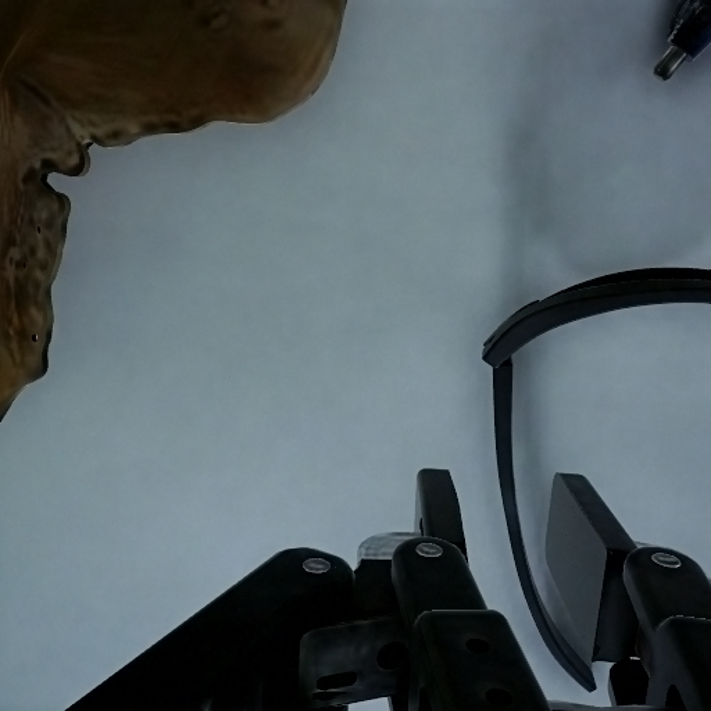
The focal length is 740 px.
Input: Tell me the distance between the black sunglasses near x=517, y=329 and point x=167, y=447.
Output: Going straight from the black sunglasses near x=517, y=329 to point x=167, y=447 covers 12.4 centimetres.
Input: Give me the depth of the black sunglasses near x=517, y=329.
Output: In camera coordinates, the black sunglasses near x=517, y=329 has a depth of 18.6 centimetres.
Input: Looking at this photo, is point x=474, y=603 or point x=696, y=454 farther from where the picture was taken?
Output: Out of point x=474, y=603 and point x=696, y=454, the one further from the camera is point x=696, y=454.
